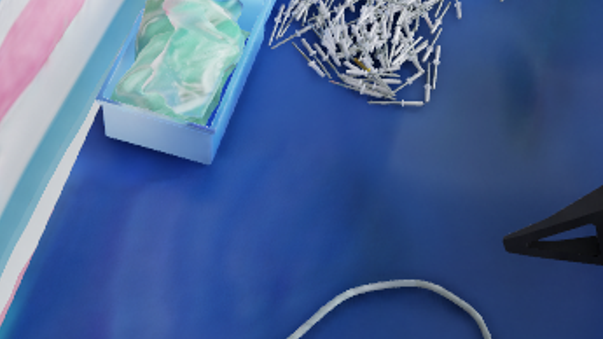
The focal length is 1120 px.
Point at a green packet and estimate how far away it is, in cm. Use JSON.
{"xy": [170, 9], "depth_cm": 88.8}
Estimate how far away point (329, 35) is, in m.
0.969
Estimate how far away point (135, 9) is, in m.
1.075
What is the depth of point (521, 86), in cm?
97.1
